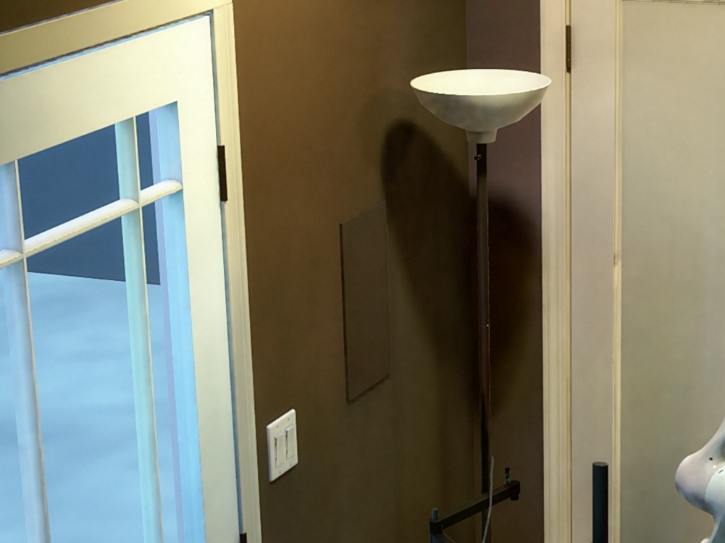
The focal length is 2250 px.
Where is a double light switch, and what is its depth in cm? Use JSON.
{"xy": [286, 418], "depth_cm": 440.4}
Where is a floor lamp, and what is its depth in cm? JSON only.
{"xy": [484, 100], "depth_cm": 441.1}
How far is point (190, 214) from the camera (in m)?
3.96
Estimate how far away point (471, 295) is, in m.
5.24
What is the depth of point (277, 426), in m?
4.37
